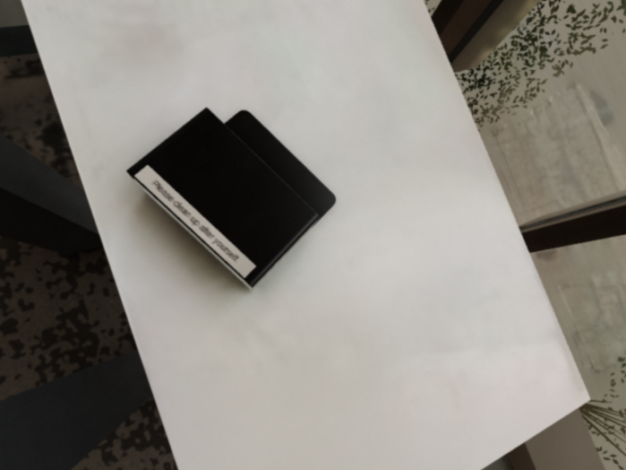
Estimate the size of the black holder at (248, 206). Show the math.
Actual size ≈ 12.4 cm
Opposite edges: (175, 131), (295, 245)
Apparent size = sqrt((295 - 175)^2 + (245 - 131)^2) = 166 px
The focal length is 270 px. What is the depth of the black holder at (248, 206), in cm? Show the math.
Distance = focal length * actual size / apparent size = 270 * 12.4 / 166 = 20.2 cm
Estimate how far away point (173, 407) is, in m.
0.217
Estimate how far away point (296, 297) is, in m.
0.247
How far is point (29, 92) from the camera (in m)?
0.919
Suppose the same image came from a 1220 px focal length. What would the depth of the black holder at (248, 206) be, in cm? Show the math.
Distance = focal length * actual size / apparent size = 1220 * 12.4 / 166 = 91.1 cm
